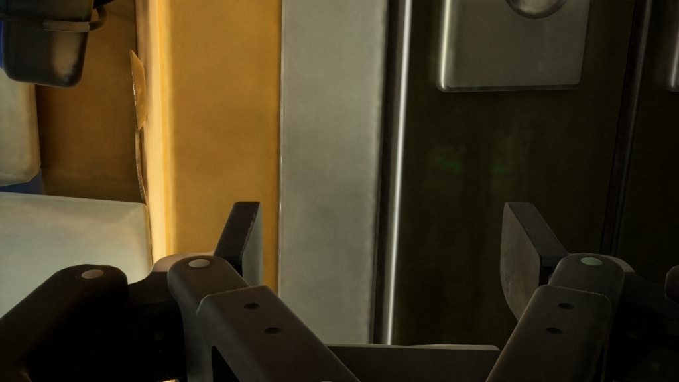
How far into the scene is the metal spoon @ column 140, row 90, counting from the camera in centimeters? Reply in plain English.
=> 34.2 centimeters.
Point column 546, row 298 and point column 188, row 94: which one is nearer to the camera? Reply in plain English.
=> Point column 546, row 298 is nearer the lens.
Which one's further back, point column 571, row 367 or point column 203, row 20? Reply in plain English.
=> Farther: point column 203, row 20
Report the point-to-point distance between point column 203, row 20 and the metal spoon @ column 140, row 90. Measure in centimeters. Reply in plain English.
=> Around 10.9 centimeters.
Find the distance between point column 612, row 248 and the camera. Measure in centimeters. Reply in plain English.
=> Roughly 30.6 centimeters.
